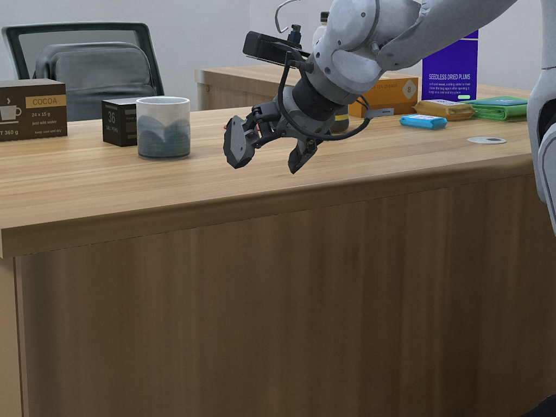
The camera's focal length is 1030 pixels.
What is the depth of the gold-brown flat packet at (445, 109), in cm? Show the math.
Actual span ≈ 12.7 cm
Edges: (415, 104), (472, 114)
Apparent span = √((472 - 415)² + (114 - 104)²) = 58 px
Depth = focal length × actual span / apparent span = 1030 × 12.7 / 58 = 225.5 cm
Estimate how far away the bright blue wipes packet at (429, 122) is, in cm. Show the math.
Actual span ≈ 9.3 cm
Edges: (400, 119), (446, 124)
Apparent span = √((446 - 400)² + (124 - 119)²) = 46 px
Depth = focal length × actual span / apparent span = 1030 × 9.3 / 46 = 208.2 cm
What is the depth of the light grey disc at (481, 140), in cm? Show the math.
Actual span ≈ 7.3 cm
Edges: (466, 140), (505, 140)
Apparent span = 505 - 466 = 39 px
Depth = focal length × actual span / apparent span = 1030 × 7.3 / 39 = 192.8 cm
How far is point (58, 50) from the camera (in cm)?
276.0
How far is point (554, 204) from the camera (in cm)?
142.3
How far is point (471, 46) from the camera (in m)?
2.284
